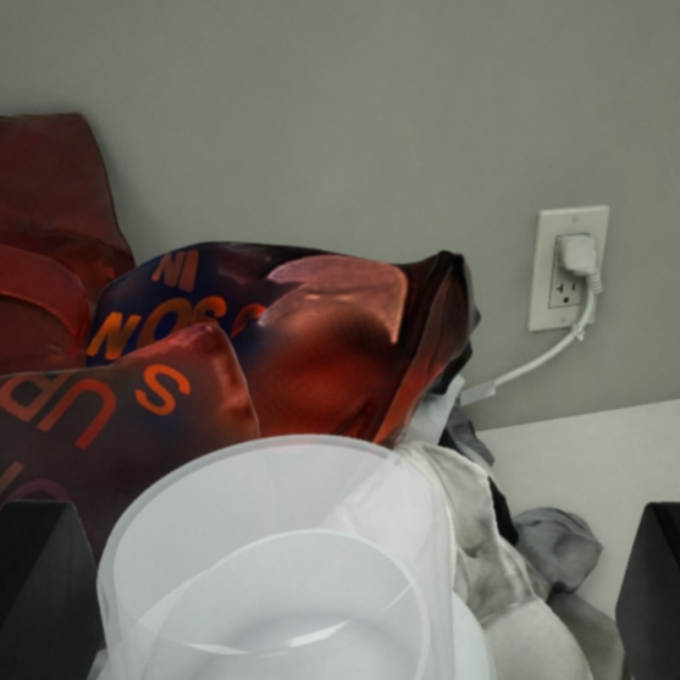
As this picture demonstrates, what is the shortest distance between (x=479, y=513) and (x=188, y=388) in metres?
0.20

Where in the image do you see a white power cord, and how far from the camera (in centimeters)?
(477, 394), 58.4 centimeters

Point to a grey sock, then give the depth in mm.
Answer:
(568, 557), 461 mm

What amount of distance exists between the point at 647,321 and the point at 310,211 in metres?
0.36

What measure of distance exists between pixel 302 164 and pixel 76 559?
1.622 feet

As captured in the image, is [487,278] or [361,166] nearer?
[361,166]

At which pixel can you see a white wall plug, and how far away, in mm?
(571, 255), 602 mm

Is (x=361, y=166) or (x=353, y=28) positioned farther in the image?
(x=361, y=166)

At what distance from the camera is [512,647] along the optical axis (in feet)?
1.12

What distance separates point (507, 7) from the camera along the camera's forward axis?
0.54 m

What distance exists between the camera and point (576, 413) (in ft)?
2.31

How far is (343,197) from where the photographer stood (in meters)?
0.56

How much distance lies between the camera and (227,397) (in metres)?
0.27

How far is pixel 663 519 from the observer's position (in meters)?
0.07

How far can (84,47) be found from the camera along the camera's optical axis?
487 millimetres

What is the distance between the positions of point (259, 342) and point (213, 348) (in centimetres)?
10.1

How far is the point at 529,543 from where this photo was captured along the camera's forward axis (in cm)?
48.6

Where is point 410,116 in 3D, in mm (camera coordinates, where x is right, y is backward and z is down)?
(56, -551, -176)

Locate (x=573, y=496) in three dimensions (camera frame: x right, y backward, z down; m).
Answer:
(0.198, -0.580, 0.133)

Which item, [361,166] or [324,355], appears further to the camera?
[361,166]
